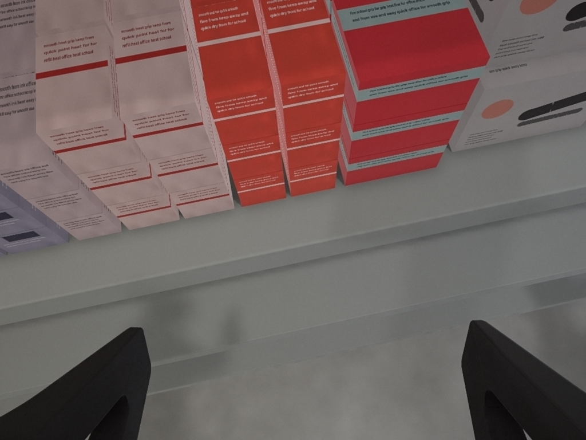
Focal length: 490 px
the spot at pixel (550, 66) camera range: 31 centimeters.
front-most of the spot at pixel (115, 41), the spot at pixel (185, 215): The spot at pixel (115, 41).
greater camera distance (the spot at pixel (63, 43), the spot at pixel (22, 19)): The spot at pixel (22, 19).
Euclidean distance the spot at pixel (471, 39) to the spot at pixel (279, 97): 11 centimeters.
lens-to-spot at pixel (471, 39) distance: 27 centimeters.
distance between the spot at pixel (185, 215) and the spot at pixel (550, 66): 27 centimeters.
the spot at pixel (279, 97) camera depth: 28 centimeters.
